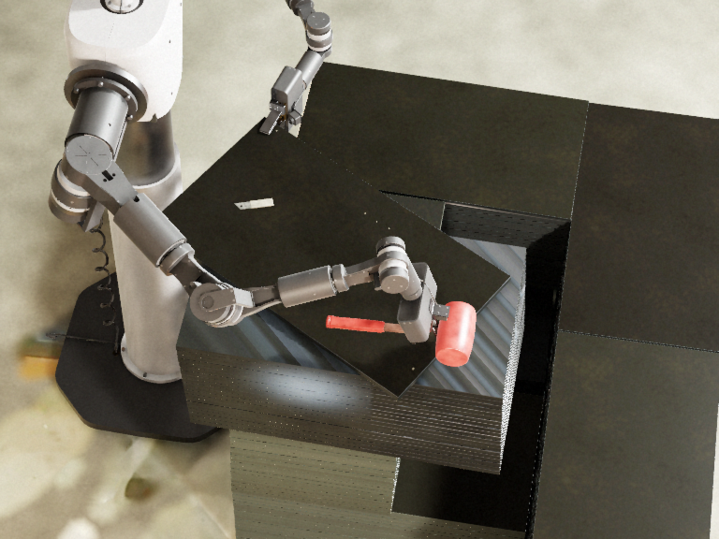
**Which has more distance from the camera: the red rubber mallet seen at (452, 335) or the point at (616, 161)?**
the point at (616, 161)

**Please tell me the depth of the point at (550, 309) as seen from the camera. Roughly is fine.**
5.1 m

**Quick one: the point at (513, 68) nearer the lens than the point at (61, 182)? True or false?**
false

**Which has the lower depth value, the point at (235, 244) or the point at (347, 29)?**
the point at (235, 244)

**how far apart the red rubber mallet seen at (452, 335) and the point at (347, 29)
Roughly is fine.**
2.1 m

